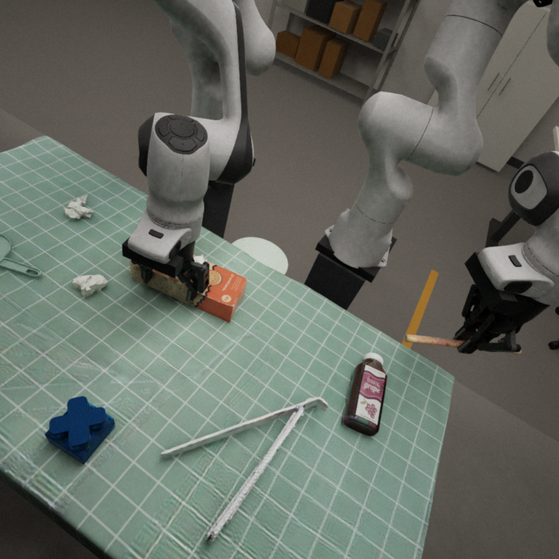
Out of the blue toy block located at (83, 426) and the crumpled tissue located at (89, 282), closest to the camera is the blue toy block.
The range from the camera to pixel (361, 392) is 691 millimeters.
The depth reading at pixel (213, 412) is 635 millimeters.
